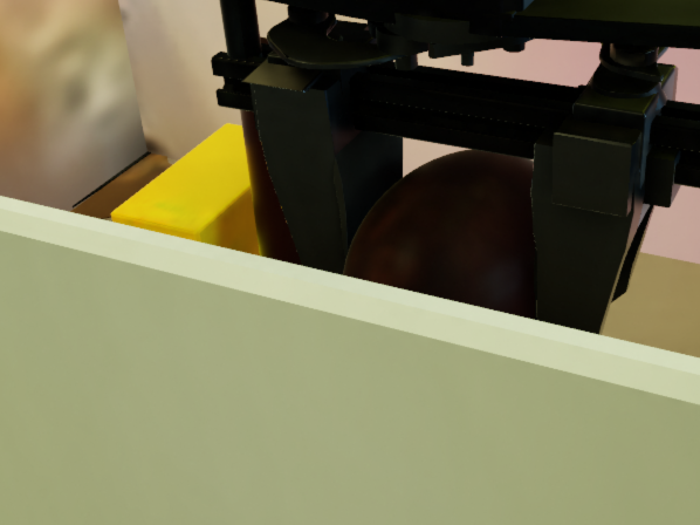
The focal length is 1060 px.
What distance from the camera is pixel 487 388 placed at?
0.451ft

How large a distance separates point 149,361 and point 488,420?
0.057 m

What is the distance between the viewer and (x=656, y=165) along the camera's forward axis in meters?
0.169

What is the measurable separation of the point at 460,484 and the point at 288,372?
29mm

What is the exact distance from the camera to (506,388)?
0.446 ft

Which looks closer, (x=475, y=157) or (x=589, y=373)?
(x=589, y=373)

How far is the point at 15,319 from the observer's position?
0.587 ft

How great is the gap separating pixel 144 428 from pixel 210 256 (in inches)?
1.59

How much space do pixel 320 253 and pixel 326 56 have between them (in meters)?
0.043

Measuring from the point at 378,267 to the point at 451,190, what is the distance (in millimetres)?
20

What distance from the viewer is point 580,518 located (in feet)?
0.465

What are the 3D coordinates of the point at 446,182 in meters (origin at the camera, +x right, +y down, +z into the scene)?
(0.017, -0.014, 0.190)

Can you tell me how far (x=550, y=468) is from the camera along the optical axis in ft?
0.458

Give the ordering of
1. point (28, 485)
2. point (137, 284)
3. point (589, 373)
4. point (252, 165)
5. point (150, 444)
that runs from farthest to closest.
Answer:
point (252, 165) > point (28, 485) > point (150, 444) > point (137, 284) > point (589, 373)

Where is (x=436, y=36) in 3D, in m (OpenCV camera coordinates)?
(0.014, -0.036, 0.168)

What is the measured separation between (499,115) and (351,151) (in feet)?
0.097

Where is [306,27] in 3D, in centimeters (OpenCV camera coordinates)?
(-0.8, -4.2, 18.8)

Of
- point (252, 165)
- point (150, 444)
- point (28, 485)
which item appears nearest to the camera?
point (150, 444)

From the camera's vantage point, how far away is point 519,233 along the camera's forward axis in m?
0.186

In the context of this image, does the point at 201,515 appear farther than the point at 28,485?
No

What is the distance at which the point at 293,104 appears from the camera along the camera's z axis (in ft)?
0.617

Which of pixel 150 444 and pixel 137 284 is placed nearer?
pixel 137 284

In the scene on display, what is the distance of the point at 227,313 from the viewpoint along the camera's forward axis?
6.04 inches
